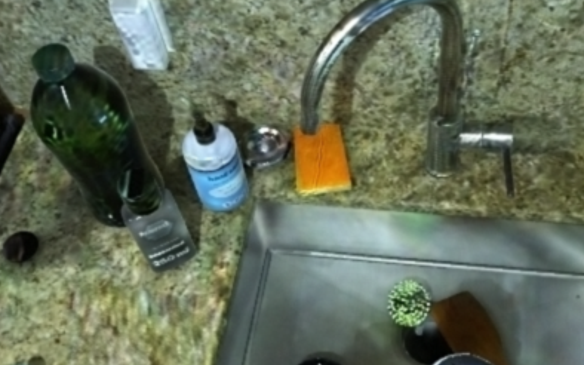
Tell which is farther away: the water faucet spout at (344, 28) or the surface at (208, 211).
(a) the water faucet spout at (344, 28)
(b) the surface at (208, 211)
(b) the surface at (208, 211)
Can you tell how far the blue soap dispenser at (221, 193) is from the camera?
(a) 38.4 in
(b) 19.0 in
(a) 38.4 in
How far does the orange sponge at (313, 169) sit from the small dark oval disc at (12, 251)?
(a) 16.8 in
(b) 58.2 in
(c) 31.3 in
(a) 16.8 in
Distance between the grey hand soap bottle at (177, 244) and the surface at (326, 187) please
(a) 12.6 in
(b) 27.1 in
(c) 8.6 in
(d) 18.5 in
(c) 8.6 in
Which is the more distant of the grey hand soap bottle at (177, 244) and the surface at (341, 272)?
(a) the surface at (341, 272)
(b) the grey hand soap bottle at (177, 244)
(a) the surface at (341, 272)
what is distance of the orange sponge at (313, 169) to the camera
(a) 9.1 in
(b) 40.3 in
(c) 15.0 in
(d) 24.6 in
(b) 40.3 in
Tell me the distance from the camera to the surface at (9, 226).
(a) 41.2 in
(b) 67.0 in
(a) 41.2 in
